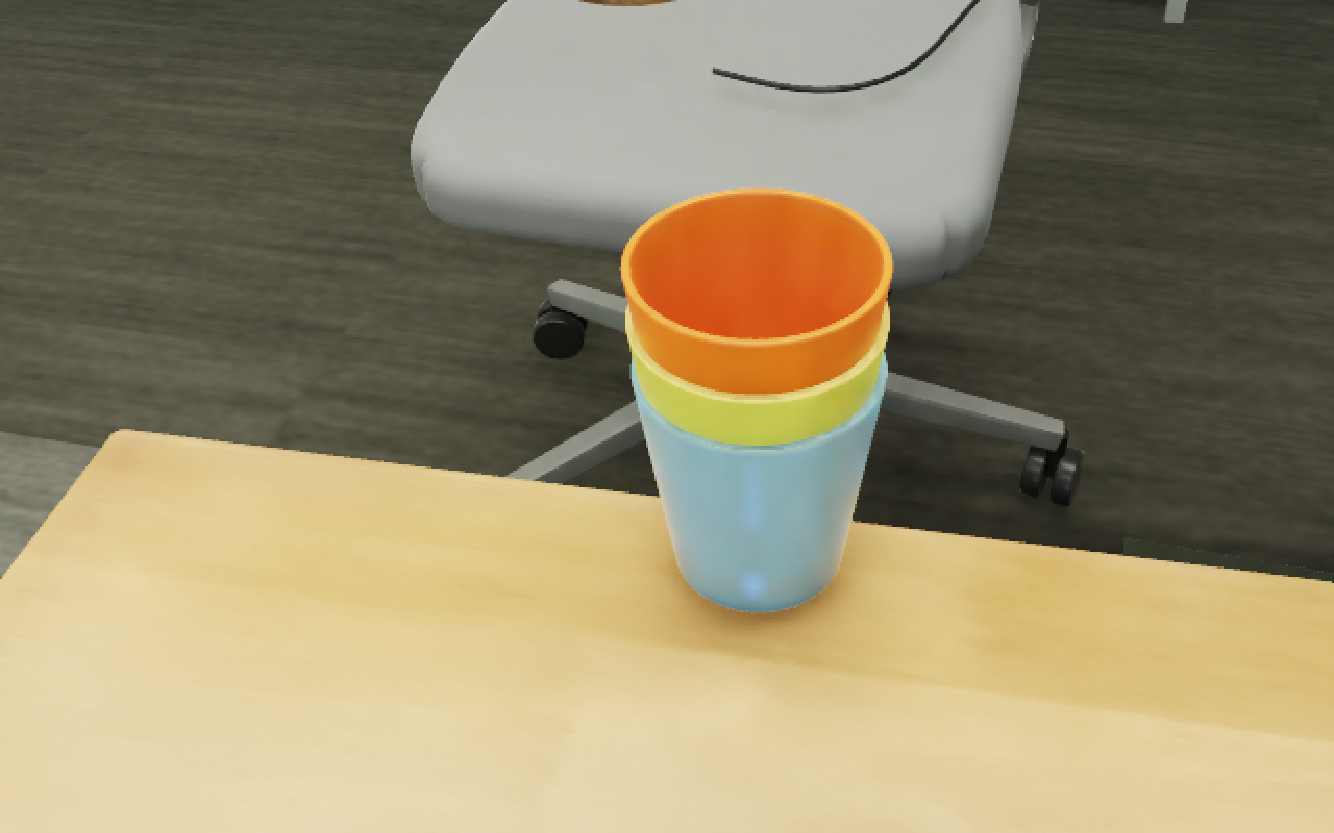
Prompt: What's the orange cup at (803, 259)'s width?
A) 4 cm
B) 24 cm
C) 7 cm
D) 13 cm
Response: C)

Prompt: distance camera the blue cup at (740, 507)
A) 73 cm
B) 42 cm
Response: B)

